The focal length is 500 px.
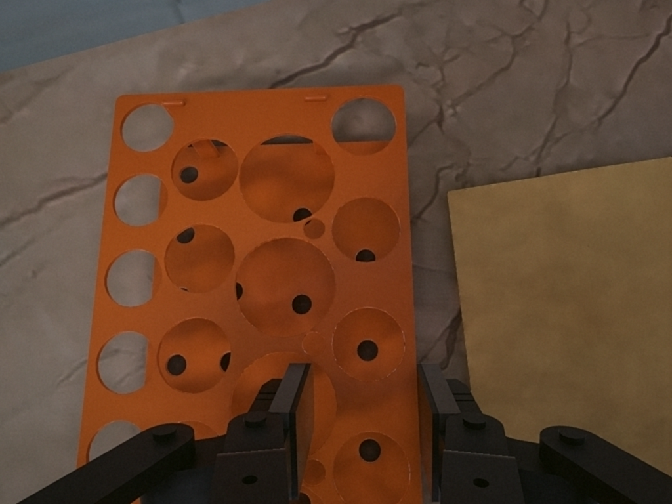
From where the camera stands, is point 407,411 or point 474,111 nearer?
point 407,411

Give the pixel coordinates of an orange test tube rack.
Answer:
(231, 213)

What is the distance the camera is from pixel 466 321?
0.202m

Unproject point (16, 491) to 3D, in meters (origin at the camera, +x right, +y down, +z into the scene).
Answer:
(-0.123, 0.092, 0.194)

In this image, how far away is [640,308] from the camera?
0.662 feet

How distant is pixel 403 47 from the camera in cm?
23.3

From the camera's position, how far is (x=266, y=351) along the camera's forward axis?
0.149 metres

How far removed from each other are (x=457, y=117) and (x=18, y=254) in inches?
7.86

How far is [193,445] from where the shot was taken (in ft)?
0.346

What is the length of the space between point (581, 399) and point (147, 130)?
0.701ft

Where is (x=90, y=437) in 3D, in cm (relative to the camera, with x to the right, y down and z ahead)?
(-7.1, 5.4, 14.6)

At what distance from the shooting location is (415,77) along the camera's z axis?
0.752ft

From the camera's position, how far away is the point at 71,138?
0.227m

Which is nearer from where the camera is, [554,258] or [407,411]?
[407,411]

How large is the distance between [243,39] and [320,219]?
12.5 centimetres

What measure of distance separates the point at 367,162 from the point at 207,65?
0.116 m

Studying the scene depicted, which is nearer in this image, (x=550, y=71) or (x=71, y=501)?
(x=71, y=501)

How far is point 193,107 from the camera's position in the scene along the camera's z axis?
0.558 feet
